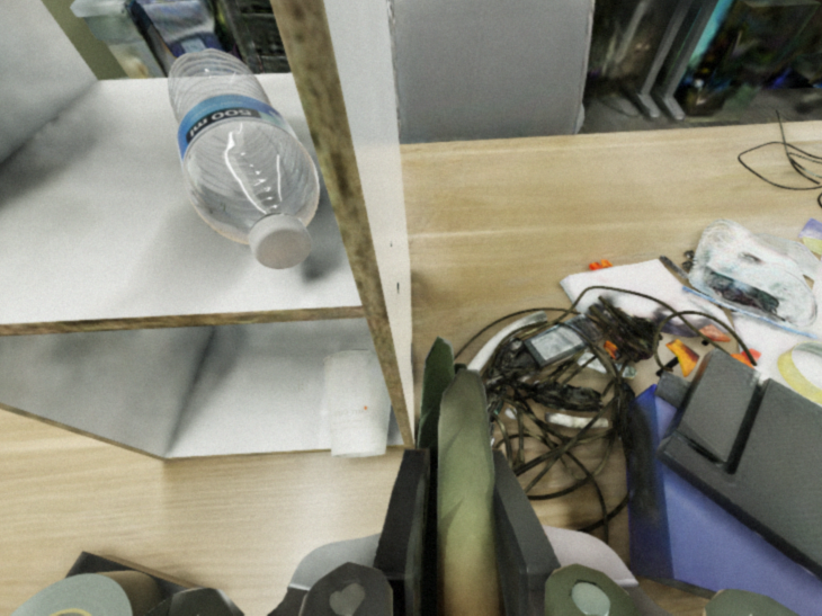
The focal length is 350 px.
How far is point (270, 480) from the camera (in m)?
0.41
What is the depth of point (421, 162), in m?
0.80
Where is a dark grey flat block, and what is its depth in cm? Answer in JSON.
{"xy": [819, 480], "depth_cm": 31.4}
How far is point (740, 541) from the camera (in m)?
0.30
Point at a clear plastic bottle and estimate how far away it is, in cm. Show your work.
Location: (240, 145)
Edge pixels: (180, 160), (289, 125)
Span in pixels = √((289 - 180)² + (160 - 125)²) = 114 px
Physical span ≈ 5.7 cm
Distance from the camera = focal length × physical span / span in pixels = 350 × 5.7 / 114 = 17.5 cm
